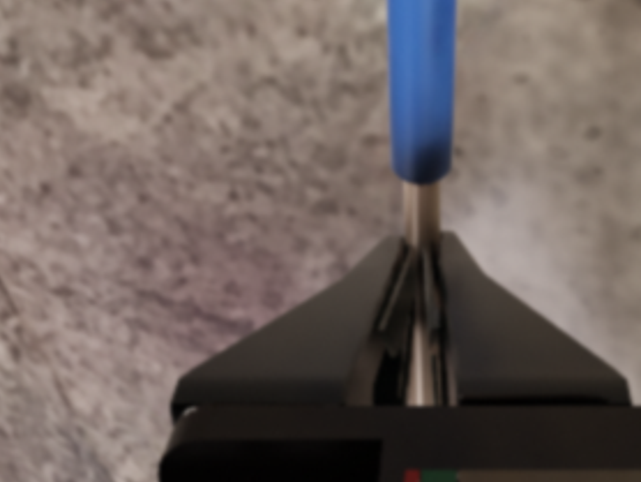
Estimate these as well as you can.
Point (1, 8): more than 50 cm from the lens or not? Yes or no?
No.

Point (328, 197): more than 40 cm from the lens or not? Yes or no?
No.

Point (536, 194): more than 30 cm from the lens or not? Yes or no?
No.

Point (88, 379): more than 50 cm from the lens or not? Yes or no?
No.

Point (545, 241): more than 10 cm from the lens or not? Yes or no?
Yes.

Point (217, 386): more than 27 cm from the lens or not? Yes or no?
No.

